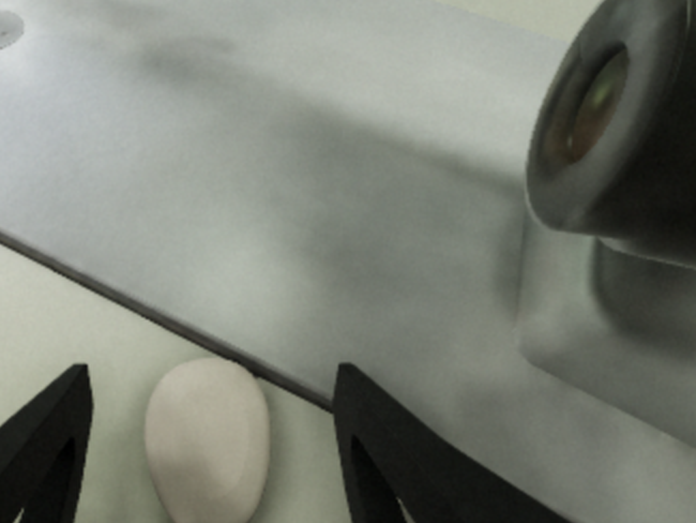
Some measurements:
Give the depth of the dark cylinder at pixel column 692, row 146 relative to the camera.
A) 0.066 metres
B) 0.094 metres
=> A
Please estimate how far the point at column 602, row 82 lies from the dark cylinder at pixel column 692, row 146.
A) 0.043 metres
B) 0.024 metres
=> B
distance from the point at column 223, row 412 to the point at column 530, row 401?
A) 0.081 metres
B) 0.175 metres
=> A
